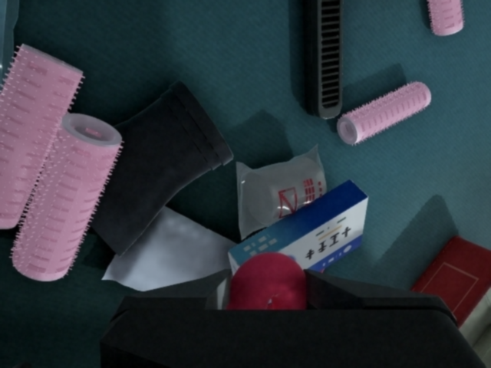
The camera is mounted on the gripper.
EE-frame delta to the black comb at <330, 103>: 1.9 inches right, 1.9 inches up, 6.2 inches forward
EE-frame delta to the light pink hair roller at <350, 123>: 2.5 inches right, 1.4 inches up, 6.6 inches forward
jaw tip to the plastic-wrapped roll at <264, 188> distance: 4.5 inches
